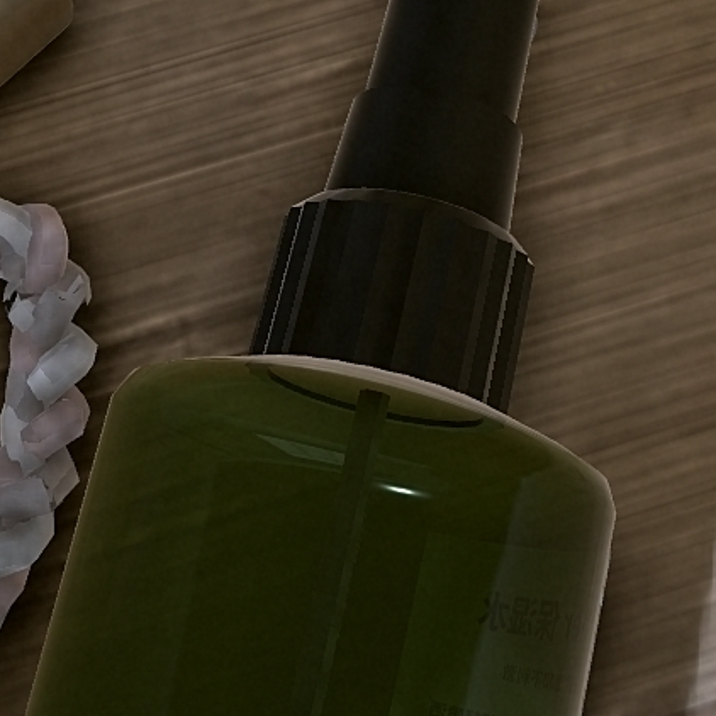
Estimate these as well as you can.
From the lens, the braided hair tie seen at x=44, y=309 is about 5.6 in away.
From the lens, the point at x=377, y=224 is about 4.7 in away.
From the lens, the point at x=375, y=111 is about 5.0 in away.
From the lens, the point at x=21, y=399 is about 5.5 in away.
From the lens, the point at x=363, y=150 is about 4.9 in away.
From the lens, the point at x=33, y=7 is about 5.7 in away.
